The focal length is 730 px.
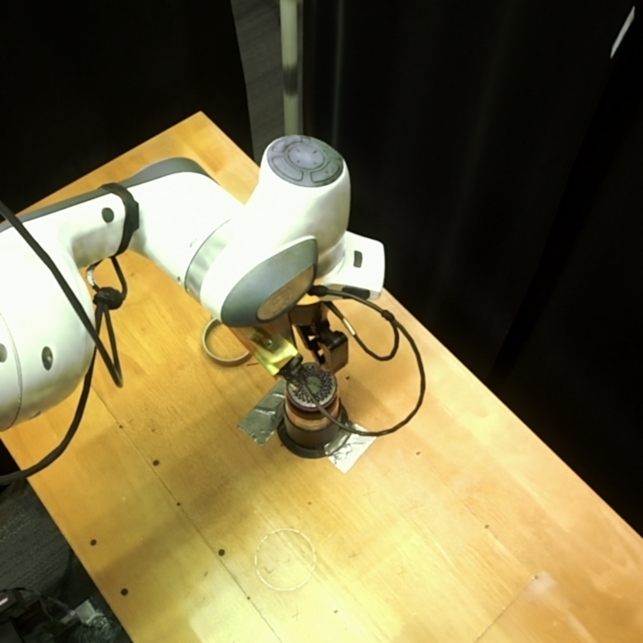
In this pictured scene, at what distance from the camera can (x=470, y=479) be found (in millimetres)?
1026

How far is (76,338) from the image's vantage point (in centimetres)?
47.1

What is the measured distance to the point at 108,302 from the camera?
596mm

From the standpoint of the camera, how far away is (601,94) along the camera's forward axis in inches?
34.42

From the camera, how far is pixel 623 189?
1.07 meters

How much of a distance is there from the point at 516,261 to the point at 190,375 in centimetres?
56.5

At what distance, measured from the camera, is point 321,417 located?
95.9cm

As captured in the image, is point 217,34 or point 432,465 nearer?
point 432,465

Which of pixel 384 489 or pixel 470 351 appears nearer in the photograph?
pixel 384 489

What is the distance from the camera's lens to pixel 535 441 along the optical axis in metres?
1.05

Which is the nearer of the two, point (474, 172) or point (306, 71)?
point (474, 172)

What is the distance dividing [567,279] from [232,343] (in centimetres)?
60.9

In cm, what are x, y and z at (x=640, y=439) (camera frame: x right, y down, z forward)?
(56.3, 20.9, 129.7)

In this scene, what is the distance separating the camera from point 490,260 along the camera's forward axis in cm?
129.7

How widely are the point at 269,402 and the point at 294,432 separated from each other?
0.283 ft

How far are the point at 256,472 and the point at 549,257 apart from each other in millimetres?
681

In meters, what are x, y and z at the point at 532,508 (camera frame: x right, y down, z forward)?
(0.289, 0.257, 1.006)
